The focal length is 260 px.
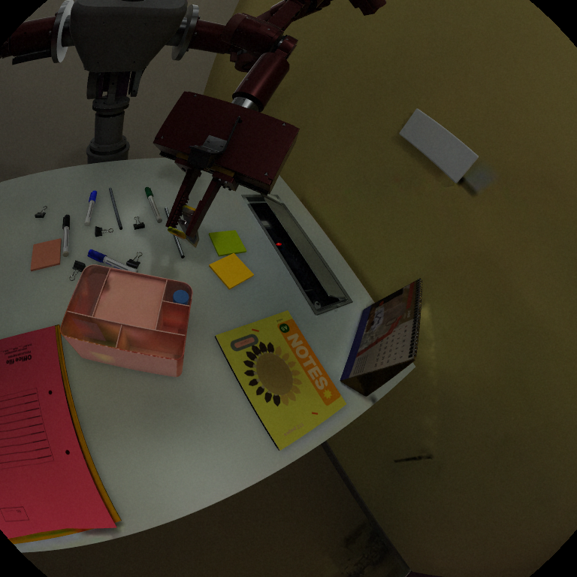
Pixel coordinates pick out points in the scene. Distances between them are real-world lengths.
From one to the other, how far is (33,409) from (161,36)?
2.609 feet

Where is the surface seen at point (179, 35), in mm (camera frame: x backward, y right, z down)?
(-385, -272, -634)

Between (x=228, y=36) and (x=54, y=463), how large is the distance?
0.67 meters

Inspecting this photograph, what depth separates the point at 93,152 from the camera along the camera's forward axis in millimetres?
591

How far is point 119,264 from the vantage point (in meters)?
0.45

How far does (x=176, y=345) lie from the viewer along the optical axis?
1.257 feet

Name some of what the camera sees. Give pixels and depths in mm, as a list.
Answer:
- grey cable hatch (323, 310): 619 mm
- desk calendar (394, 318): 526 mm
- pink organizer (129, 309): 341 mm
- yellow folder (101, 488): 228 mm
- yellow notebook (262, 360): 473 mm

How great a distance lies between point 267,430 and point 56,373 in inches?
14.71

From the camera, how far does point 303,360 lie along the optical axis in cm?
50.9

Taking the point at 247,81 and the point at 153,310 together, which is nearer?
the point at 247,81

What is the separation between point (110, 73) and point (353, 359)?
990 millimetres

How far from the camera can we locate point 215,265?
0.56 m

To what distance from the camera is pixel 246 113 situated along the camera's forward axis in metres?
0.26

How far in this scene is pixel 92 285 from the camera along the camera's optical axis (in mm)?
373

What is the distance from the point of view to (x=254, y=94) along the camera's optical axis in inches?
10.03

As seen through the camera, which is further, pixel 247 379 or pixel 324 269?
pixel 324 269

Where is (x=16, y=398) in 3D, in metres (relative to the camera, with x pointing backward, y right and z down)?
(-0.222, -0.436, 0.177)

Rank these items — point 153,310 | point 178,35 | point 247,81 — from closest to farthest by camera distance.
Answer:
point 247,81 < point 153,310 < point 178,35
